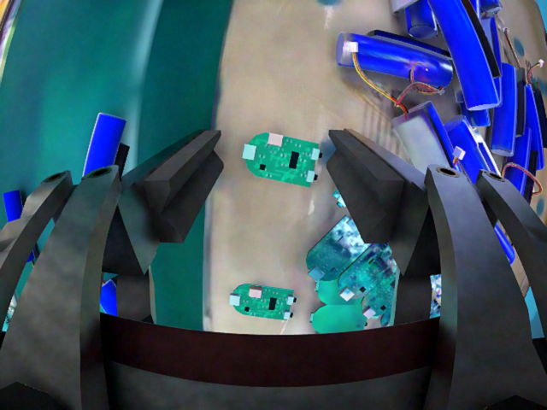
Looking through the camera, the spot at pixel (269, 303) is about 14.4 centimetres away.
Checking the spot at pixel (512, 86) against the spot at pixel (446, 333), the farther from the camera turns out to be the spot at pixel (512, 86).
The vector from the green circuit board at (262, 155) to the spot at pixel (512, 86) has a length of 18.2 centimetres.
In this image, the depth of the green circuit board at (262, 155) is roughly 12.7 centimetres.
Looking at the spot at pixel (403, 341) and the spot at pixel (281, 305), the camera sits closer to the spot at pixel (403, 341).
In camera coordinates, the spot at pixel (467, 200) has a depth of 3.2 centimetres.
The z-distance from the camera to the spot at pixel (498, 137) is 10.9 centimetres.
